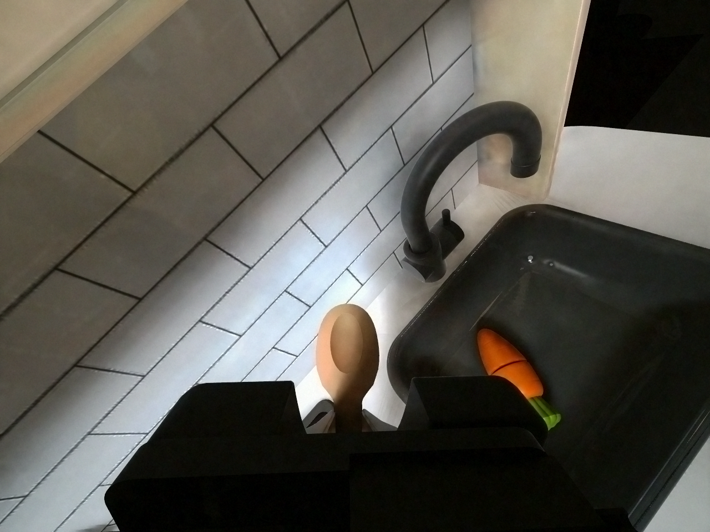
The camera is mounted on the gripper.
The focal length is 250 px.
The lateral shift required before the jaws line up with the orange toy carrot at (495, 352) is one hundred thirty-nine millimetres right.
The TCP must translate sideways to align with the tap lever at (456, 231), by one hundred eleven millimetres right.
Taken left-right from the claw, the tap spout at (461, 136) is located seventy-six millimetres right.
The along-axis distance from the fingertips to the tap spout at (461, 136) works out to seventy-two millimetres.
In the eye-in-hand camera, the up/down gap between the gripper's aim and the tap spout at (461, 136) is one hundred fifty-five millimetres up.
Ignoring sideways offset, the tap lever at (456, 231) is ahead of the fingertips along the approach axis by one hundred thirty-two millimetres.
